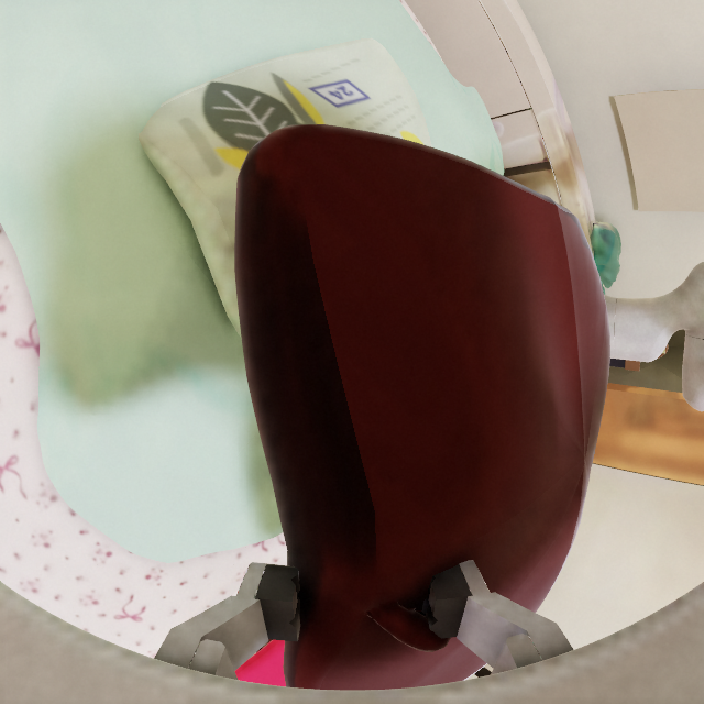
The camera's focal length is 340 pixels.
**Question:** What's farther from the viewpoint: the spot at (167, 430) or the spot at (303, 283)?
**Answer:** spot at (167, 430)

**Question:** Work out how far the spot at (439, 386) is from the camera's viewpoint. In centimeters, please.
**Answer:** 7.5

**Question:** please estimate depth for the spot at (570, 382)
In centimeters, please.
**Answer:** 12.6

**Question:** How far away from the viewer does the spot at (265, 173) sit in centimeters?
**Answer:** 7.3

**Question:** Estimate the camera's range to the spot at (150, 505). In centimeters, please.
**Answer:** 17.0

**Question:** Checking: how far is the spot at (415, 443) from my camera right now in centimeters?
**Answer:** 7.2

